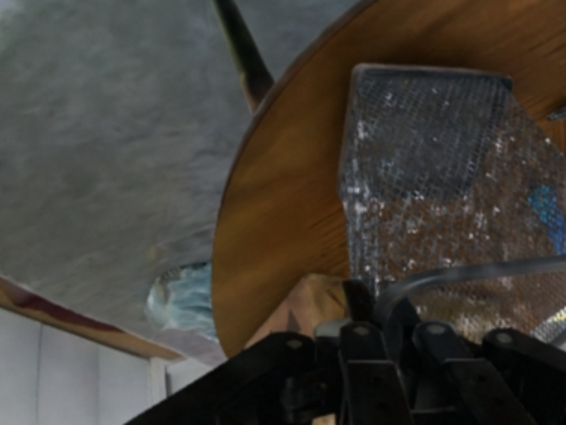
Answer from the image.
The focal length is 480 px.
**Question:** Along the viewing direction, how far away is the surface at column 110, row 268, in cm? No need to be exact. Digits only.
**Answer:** 105

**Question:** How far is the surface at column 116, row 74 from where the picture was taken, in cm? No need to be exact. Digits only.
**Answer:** 70

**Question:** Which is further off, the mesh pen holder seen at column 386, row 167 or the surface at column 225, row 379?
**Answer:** mesh pen holder seen at column 386, row 167

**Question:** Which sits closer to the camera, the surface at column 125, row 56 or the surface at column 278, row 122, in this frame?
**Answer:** surface at column 278, row 122

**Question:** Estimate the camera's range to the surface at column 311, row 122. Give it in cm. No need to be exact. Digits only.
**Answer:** 22

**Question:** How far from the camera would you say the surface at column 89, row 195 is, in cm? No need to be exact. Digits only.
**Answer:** 87

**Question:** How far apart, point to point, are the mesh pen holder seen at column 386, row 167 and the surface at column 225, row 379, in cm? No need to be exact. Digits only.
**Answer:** 16

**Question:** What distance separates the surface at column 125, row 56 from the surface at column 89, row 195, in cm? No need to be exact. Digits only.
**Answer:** 31

